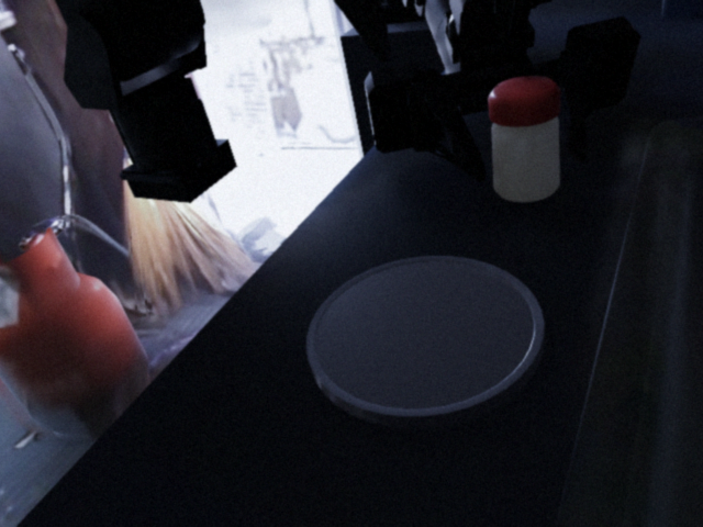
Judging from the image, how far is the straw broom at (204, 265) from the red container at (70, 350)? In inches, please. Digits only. 22
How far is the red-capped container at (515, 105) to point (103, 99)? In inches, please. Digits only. 10
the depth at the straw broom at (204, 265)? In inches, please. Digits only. 68
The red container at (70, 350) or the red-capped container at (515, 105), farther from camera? red container
